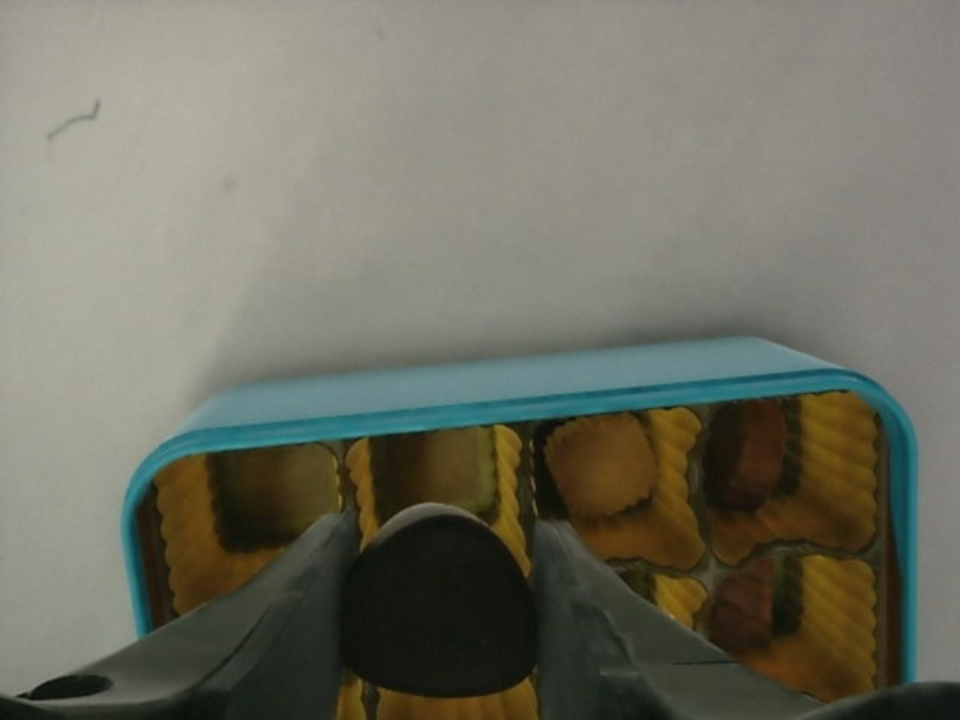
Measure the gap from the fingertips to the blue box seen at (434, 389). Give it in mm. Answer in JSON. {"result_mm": 71}
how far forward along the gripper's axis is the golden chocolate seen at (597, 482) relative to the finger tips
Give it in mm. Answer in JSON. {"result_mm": 58}
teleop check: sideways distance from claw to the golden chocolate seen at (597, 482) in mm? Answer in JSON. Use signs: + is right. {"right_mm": 38}
